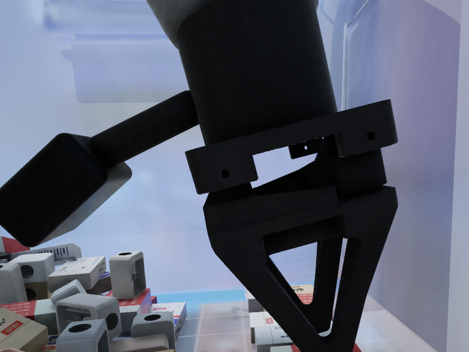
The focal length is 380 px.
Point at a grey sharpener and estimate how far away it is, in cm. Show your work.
Pixel: (123, 264)
Edge pixels: (125, 251), (130, 298)
Size in the image = √((130 - 125)² + (298 - 251)²) = 47 px
Actual size ≈ 3.1 cm
Depth = focal length · actual size / size in the image = 380 · 3.1 / 47 = 25.1 cm
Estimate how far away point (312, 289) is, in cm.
28.3
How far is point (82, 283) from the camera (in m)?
0.23
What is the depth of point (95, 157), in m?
0.14
